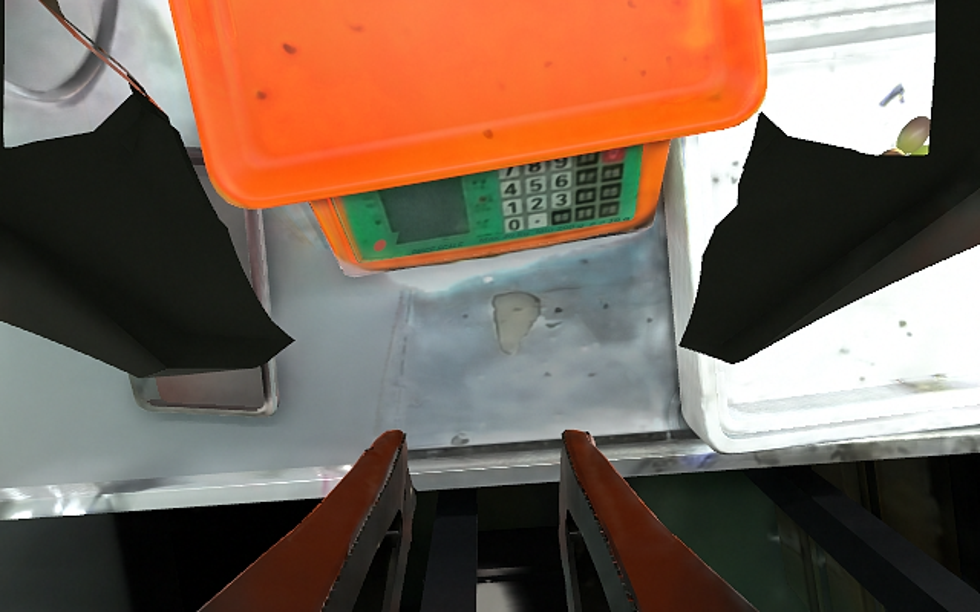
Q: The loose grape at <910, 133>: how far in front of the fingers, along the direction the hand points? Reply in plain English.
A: Around 32.1 cm to go.
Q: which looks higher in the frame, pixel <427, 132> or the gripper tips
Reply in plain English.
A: Pixel <427, 132> is higher in the frame.
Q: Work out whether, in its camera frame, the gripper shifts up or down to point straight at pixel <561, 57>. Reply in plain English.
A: Direction: up.
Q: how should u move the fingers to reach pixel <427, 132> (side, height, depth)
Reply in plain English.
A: Move the gripper 3.2 cm left, 0.7 cm up and 23.0 cm forward.
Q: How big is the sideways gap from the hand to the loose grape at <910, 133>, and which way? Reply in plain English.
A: Approximately 29.5 cm right.
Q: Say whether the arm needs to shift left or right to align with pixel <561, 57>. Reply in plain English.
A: Easy: right.
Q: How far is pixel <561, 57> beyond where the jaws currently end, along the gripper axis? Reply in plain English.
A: 24.7 cm or so.
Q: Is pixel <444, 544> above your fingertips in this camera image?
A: No.
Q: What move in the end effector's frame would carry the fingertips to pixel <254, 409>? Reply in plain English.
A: The fingertips will meet pixel <254, 409> after a gripper-frame move of 17.4 cm left, 19.8 cm down and 24.2 cm forward.
